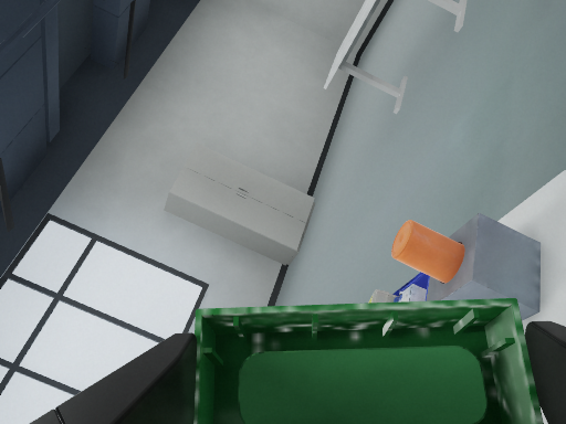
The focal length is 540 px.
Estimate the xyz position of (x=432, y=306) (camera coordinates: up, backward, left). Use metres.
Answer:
(-0.019, -0.106, -0.030)

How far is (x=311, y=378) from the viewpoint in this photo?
0.339 ft

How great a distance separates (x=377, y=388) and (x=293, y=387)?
1.6 centimetres

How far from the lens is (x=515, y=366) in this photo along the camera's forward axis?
10.5 cm

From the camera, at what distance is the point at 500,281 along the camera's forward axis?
1.805 ft

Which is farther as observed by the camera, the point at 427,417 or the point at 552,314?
the point at 552,314

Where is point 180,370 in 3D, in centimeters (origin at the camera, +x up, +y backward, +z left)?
(-2.7, -9.0, 1.7)

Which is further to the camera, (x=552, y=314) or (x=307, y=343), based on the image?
(x=552, y=314)

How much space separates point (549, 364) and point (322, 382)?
0.040 m

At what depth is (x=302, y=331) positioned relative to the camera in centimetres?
12.3

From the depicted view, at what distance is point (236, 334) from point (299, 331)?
0.047 feet

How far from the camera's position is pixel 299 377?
104 millimetres

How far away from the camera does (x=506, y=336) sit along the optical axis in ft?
0.358

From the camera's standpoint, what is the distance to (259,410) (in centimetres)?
10.1

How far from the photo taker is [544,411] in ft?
0.317

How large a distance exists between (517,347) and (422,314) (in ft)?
0.061
